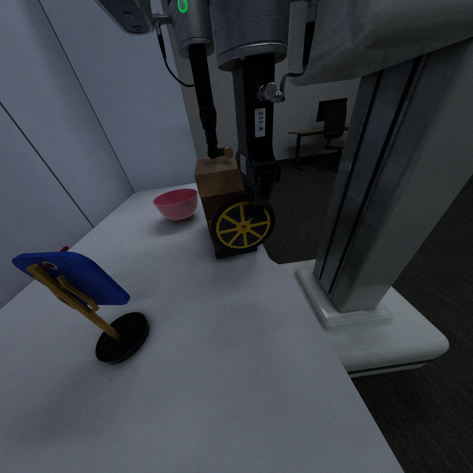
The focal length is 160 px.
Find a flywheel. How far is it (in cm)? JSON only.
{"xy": [220, 227], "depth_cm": 22.0}
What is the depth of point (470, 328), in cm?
82.0
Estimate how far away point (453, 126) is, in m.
0.269
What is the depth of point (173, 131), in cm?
81.8
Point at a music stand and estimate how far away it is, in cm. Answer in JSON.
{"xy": [125, 330], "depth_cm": 24.3}
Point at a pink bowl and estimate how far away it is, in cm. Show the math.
Location: (183, 208)
Edges: (154, 205), (197, 205)
Apparent size = 197 − 154 = 43 px
Real size ≈ 13.3 cm
Distance = focal length × real size ÷ apparent size = 160 × 13.3 ÷ 43 = 49.5 cm
